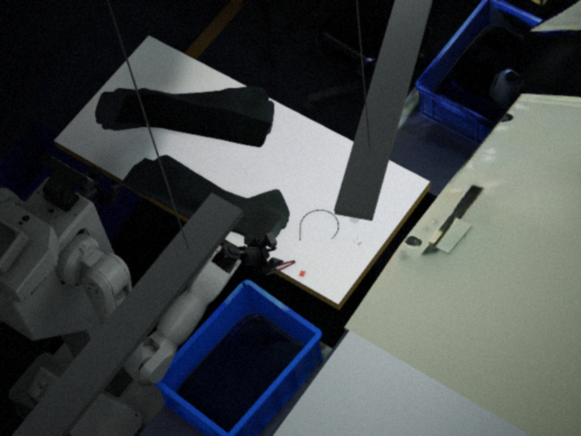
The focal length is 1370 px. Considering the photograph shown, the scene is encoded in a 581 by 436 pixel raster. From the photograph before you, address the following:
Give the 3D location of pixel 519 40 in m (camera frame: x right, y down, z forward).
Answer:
(0.860, -0.666, 5.131)

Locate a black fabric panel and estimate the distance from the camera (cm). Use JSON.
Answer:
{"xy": [252, 128], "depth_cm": 483.3}

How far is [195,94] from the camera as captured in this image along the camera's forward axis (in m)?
4.935

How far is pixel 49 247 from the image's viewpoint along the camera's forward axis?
3885mm

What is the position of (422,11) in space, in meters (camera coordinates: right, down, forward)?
(0.369, -0.576, 3.814)

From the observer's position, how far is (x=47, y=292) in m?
4.067

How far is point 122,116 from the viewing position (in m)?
4.918

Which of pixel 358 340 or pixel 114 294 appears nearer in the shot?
pixel 114 294

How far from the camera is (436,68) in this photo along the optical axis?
5.050m

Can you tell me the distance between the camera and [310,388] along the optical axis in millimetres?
4335

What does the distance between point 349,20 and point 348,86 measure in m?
0.339

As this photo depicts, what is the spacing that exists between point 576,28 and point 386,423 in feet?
5.496

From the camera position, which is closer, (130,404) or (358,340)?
(358,340)

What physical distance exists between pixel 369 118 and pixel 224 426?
52.61 inches

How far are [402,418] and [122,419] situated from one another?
1041mm

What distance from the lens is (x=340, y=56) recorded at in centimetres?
536.3

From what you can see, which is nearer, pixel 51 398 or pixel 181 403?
pixel 51 398

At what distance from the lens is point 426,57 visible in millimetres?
5851
